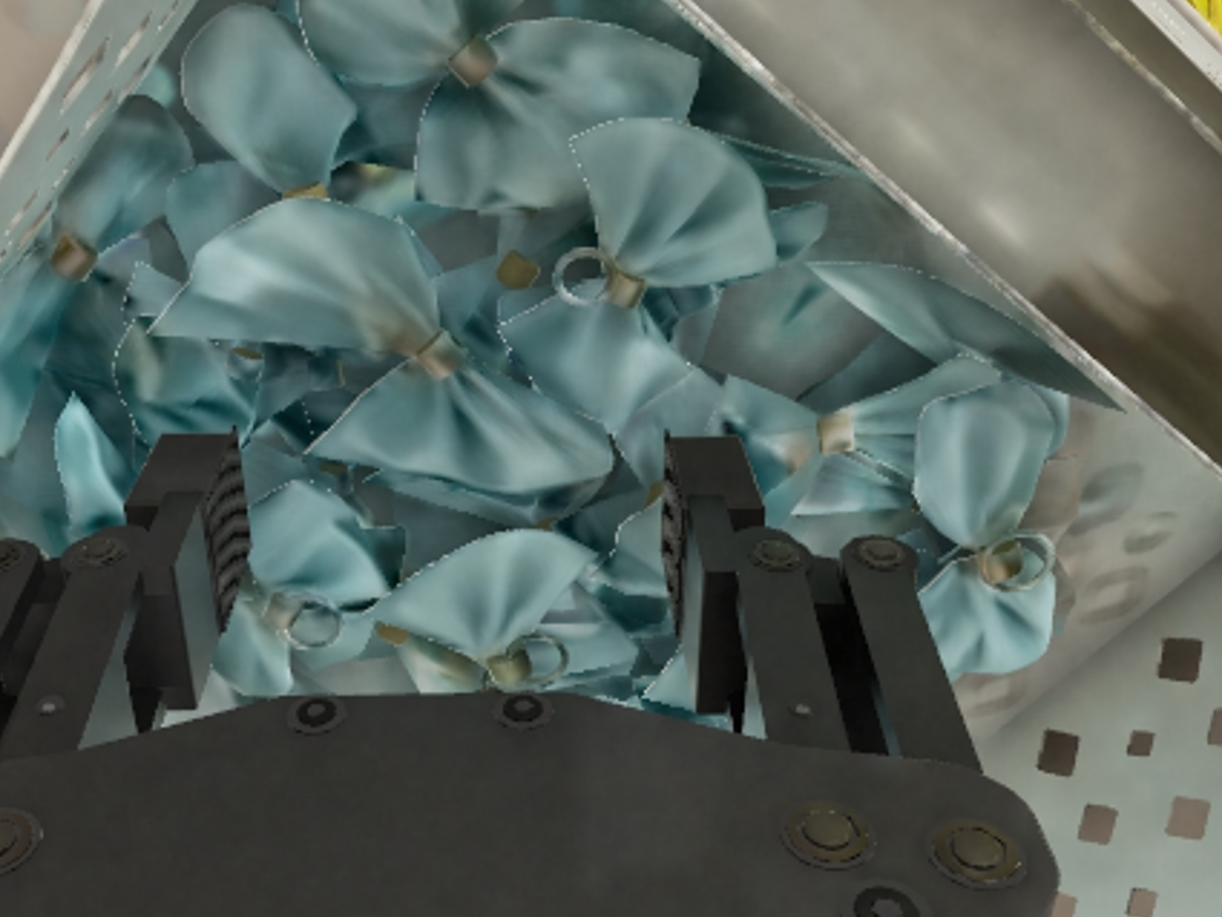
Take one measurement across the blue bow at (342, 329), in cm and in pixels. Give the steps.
Real span ≈ 5.6 cm
Edges: (215, 236), (560, 488)
Span in pixels = √((560 - 215)² + (488 - 236)²) = 427 px
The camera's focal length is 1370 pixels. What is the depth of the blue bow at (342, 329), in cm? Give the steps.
Distance from the camera = focal length × real span / span in pixels = 1370 × 5.6 / 427 = 18.0 cm
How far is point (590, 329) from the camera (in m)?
0.177
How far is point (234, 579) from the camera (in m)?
0.158
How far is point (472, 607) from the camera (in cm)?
19.6
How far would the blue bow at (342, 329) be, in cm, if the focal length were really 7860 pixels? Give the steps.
Distance from the camera = focal length × real span / span in pixels = 7860 × 5.6 / 427 = 103.1 cm
